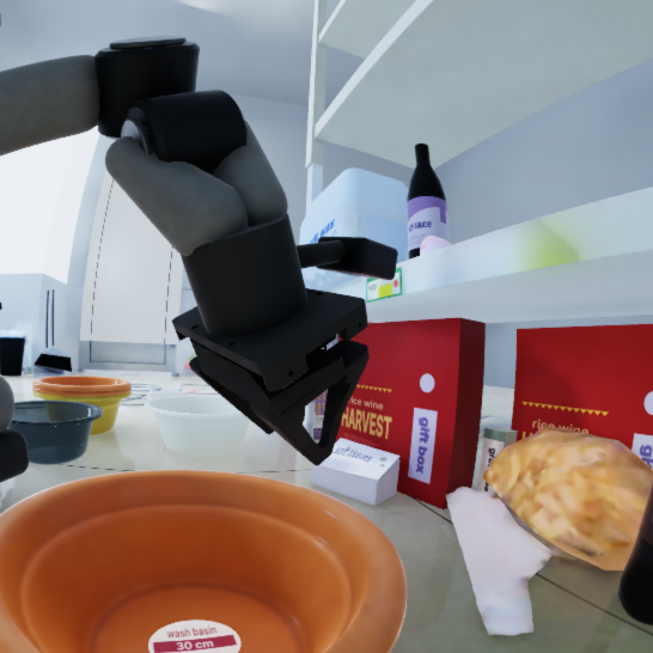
The spot at pixel (434, 11) or the white basin at pixel (209, 415): which one is nearer the camera?
Options: the spot at pixel (434, 11) | the white basin at pixel (209, 415)
the spot at pixel (434, 11)

how about the orange basin at pixel (269, 587), is it farther than 10cm from the camera
Options: Yes | No
Yes

which one is more distant the dark bottle at pixel (420, 208) or the golden-yellow bag at pixel (573, 477)
Options: the golden-yellow bag | the dark bottle
the dark bottle

What's the spatial distance between the white basin at pixel (209, 415) and the golden-yellow bag at pixel (573, 477)?
Options: 63cm | 577cm | 276cm | 132cm
63cm

What distance is the white sheet at pixel (499, 590) from the camera at?
Options: 16cm | 25cm
25cm

So which is further, the spot at pixel (376, 557) or the spot at pixel (416, 294)?
Options: the spot at pixel (376, 557) | the spot at pixel (416, 294)
the spot at pixel (416, 294)

